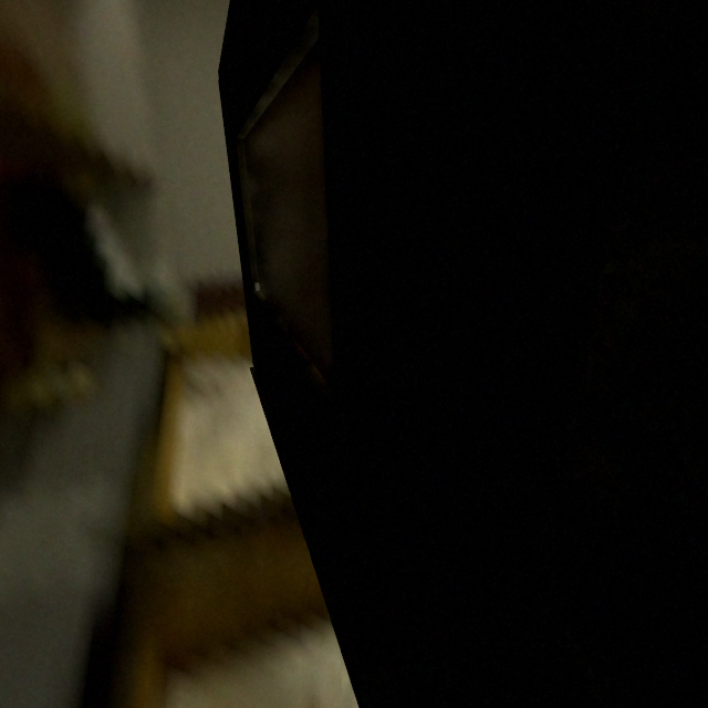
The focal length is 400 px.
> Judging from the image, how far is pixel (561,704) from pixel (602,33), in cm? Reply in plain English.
Around 222 cm.
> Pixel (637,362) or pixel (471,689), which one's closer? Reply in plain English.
Pixel (637,362), by the look of it.
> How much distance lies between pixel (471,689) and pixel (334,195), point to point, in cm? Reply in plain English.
Roughly 188 cm in a straight line.
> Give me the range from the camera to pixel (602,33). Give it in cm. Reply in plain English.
Estimated at 107 cm.
